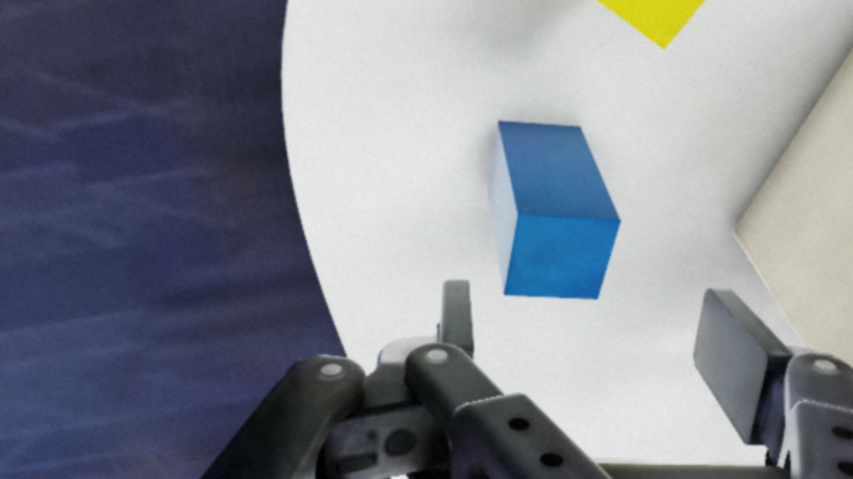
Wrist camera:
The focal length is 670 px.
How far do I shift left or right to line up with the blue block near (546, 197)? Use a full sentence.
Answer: Lining my fingers up with the blue block near (546, 197) takes a sideways move of 0.7 centimeters left.
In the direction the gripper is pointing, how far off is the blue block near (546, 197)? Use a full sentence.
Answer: Counting only the direction the gripper points, the blue block near (546, 197) is ahead of the jaw tips by 2.8 centimeters.
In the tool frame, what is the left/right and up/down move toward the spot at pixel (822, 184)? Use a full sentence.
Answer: Aligning the claw with the spot at pixel (822, 184) in the gripper's own frame takes 8.8 centimeters right and 1.9 centimeters up.
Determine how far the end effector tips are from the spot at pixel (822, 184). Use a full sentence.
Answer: Measured from the fingertips, the spot at pixel (822, 184) is 10.6 centimeters away.
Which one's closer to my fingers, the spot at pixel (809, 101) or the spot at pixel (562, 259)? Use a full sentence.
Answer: When the spot at pixel (809, 101) and the spot at pixel (562, 259) are compared by distance to the fingertips, the closer is the spot at pixel (562, 259).
